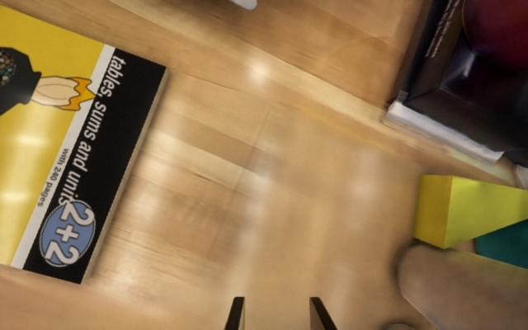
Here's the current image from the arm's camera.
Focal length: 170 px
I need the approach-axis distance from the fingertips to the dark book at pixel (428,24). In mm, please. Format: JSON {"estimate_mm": 47}
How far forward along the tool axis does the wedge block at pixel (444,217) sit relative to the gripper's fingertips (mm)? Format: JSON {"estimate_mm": 57}
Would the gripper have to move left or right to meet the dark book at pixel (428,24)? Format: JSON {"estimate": "right"}
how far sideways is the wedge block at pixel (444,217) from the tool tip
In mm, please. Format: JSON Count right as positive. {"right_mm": 176}
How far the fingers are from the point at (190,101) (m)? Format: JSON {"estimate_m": 0.201}
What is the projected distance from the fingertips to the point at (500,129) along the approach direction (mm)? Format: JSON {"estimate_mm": 37}
